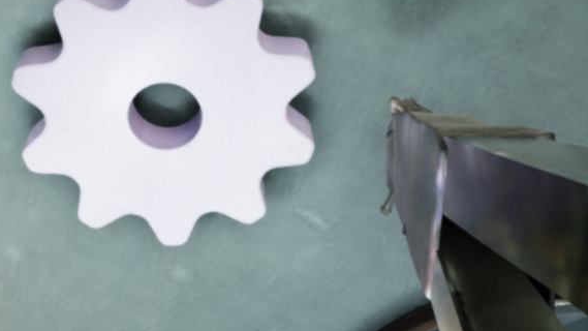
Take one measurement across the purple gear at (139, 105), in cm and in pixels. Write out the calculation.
True span ≈ 5.3 cm
Opposite edges: (27, 140), (310, 54)
Span in the image = √((310 − 27)² + (140 − 54)²) = 296 px
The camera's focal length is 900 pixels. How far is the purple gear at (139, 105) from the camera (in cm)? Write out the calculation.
Depth = focal length × true span ÷ span in the image = 900 × 5.3 ÷ 296 = 16.1 cm
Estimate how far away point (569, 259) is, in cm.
7.7
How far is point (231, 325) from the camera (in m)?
0.19
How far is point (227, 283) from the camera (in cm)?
18.4
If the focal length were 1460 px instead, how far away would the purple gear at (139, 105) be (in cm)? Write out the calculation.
Depth = focal length × true span ÷ span in the image = 1460 × 5.3 ÷ 296 = 26.1 cm
